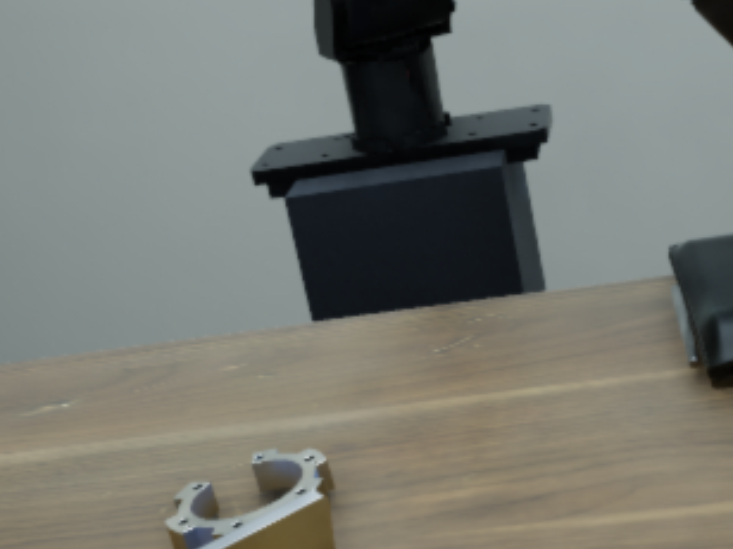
Need depth of the spot at (479,117) from the camera. No need to be exact. 99 cm
what is distance between the spot at (727,531) and the spot at (296,538)
No need to be exact. 13 cm
What depth would a depth sensor at the camera report for the spot at (727,531)? No need to be exact. 46 cm
Estimate depth: the spot at (296,538). No need to be exact. 46 cm
Find the depth of the spot at (515,186). No need to be exact. 97 cm
Between the spot at (627,374) and the spot at (429,108), which is further from where the shot was taken? the spot at (429,108)
